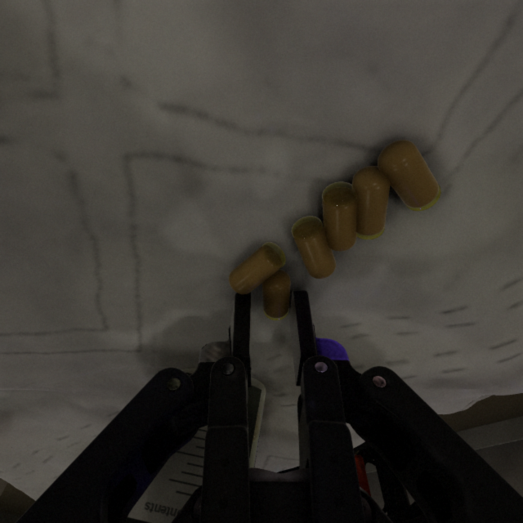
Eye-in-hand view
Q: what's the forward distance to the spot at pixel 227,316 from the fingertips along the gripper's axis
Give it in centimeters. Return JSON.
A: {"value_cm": 0.8}
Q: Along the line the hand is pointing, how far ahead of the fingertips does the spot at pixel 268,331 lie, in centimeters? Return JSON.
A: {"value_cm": 0.6}
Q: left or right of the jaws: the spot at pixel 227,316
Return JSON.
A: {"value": "left"}
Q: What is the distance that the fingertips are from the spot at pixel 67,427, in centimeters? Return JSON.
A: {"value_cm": 20.7}
